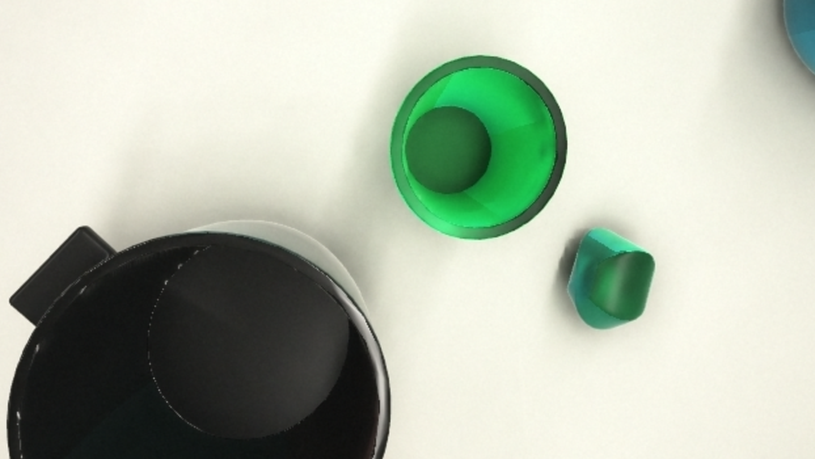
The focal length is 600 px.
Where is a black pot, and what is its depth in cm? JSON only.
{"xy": [236, 445], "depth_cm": 26.3}
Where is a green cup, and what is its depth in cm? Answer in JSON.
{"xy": [490, 184], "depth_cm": 25.8}
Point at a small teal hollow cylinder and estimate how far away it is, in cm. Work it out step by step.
Pixel: (608, 270)
Opposite edges: (597, 329), (623, 237)
Size in the image = √((623 - 597)² + (329 - 237)²) = 96 px
Physical size ≈ 4.2 cm
Distance = focal length × physical size / size in the image = 600 × 4.2 / 96 = 26.2 cm
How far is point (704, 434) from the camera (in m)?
0.289
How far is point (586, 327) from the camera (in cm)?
28.3
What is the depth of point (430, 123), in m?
0.273
